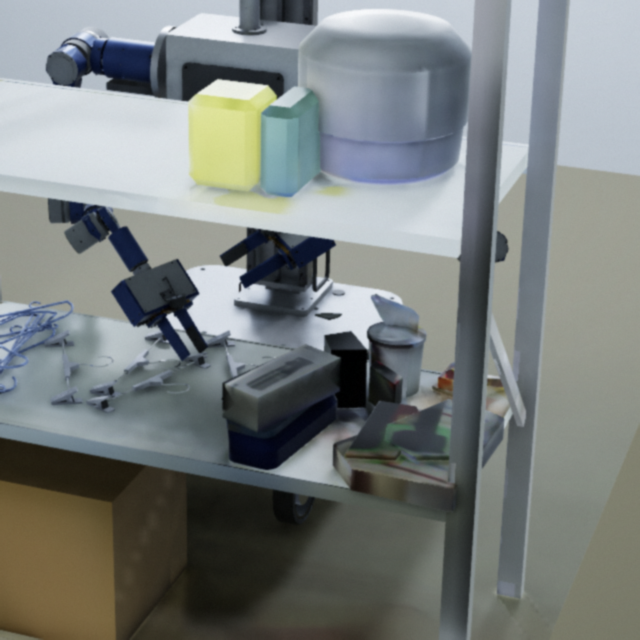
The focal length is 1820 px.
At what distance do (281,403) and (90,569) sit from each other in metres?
0.506

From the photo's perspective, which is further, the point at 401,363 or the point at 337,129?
the point at 401,363

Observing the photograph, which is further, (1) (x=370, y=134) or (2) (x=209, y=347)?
(2) (x=209, y=347)

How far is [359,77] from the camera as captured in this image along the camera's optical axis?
9.677 feet

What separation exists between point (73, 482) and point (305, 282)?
845 mm

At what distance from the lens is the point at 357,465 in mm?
3039

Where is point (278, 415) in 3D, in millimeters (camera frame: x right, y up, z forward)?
(-71, -164, 3132)

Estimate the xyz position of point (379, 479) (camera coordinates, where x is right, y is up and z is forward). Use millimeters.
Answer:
(99, -264, 3020)

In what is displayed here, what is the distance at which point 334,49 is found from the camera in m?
2.979

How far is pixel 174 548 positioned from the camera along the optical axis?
3.580m

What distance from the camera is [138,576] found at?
134.65 inches

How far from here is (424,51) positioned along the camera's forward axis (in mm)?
2964

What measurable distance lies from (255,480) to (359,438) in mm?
192

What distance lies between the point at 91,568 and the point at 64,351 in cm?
44.3

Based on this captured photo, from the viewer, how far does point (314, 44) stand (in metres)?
3.019

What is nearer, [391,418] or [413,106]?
[413,106]

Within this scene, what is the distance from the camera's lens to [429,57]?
296.4 centimetres
